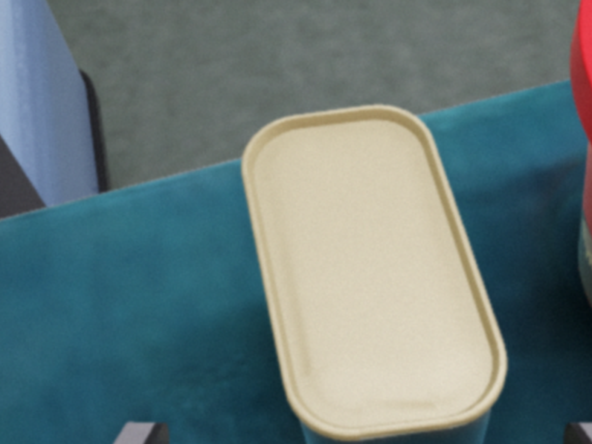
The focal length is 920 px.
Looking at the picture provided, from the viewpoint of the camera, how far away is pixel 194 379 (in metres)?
0.300

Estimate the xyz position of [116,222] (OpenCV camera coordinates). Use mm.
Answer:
(-64, 0, 333)

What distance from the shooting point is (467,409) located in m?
0.198

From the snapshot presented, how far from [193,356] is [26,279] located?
0.223 ft

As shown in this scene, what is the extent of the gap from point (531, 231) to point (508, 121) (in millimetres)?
47

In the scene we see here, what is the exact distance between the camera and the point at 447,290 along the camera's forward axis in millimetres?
213

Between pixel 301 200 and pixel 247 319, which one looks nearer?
pixel 301 200

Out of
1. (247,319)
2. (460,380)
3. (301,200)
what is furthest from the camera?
(247,319)

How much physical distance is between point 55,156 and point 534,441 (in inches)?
25.50

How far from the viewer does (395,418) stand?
20.0 cm

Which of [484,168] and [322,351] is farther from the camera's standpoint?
[484,168]

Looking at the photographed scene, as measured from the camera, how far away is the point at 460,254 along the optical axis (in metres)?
0.218

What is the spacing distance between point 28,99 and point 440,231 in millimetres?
690

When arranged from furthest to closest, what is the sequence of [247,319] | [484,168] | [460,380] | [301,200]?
[484,168]
[247,319]
[301,200]
[460,380]

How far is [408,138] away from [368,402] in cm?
7.2

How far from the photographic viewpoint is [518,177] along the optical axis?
32.6 centimetres

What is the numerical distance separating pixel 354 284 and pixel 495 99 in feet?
0.509

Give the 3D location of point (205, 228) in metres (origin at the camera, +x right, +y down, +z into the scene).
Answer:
(-0.032, 0.002, 0.328)

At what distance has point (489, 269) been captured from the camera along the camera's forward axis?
309 millimetres

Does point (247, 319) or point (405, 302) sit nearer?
point (405, 302)

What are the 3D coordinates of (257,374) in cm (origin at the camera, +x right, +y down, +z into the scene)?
(-1.2, 4.9, 29.9)

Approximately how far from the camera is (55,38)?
3.197 ft

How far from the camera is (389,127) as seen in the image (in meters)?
0.239
